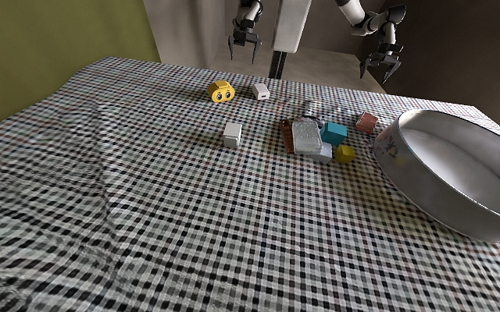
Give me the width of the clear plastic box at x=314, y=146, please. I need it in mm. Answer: Close to 54 millimetres.
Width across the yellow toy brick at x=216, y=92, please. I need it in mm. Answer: Best guess: 61 millimetres.
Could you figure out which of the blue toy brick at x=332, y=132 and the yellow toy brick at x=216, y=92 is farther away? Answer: That's the yellow toy brick.
